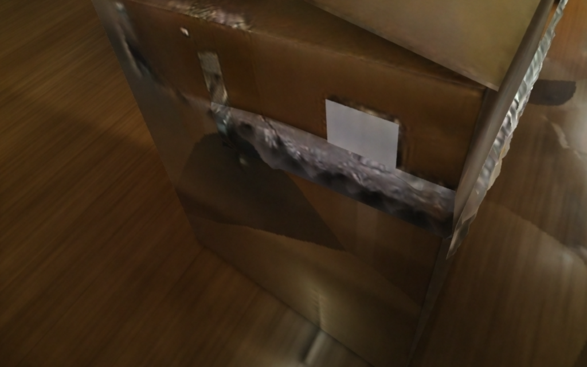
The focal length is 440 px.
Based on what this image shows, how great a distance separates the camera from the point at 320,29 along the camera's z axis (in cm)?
44.1

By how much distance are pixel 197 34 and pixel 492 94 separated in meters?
0.343

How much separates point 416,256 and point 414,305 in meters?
0.118

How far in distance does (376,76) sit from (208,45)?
238 millimetres

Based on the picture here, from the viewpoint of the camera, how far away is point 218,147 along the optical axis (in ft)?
2.287

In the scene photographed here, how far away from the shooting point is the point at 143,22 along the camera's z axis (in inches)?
23.54

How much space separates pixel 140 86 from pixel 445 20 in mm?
540

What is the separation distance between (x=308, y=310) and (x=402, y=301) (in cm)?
32.5

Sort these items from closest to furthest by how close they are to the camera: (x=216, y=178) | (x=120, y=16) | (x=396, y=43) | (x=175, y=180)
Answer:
(x=396, y=43)
(x=120, y=16)
(x=216, y=178)
(x=175, y=180)

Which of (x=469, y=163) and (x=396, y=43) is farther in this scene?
(x=469, y=163)

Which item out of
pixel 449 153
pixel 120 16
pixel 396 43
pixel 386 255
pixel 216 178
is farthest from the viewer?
pixel 216 178

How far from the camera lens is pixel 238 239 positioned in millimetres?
914

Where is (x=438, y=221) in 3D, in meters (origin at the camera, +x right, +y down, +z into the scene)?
(0.147, 0.038, 0.446)

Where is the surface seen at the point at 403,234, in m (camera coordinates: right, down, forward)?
(0.132, 0.062, 0.526)

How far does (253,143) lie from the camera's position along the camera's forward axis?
0.599 m

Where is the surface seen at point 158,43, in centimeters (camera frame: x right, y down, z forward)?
(-18.7, -19.5, 60.9)

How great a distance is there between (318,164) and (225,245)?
0.534 meters

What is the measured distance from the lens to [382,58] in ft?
1.267

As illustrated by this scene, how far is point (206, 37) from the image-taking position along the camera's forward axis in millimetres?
527

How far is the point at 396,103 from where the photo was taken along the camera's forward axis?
1.317 feet

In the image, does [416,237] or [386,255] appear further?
[386,255]

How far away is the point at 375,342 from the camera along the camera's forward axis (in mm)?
796

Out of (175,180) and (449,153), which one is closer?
(449,153)
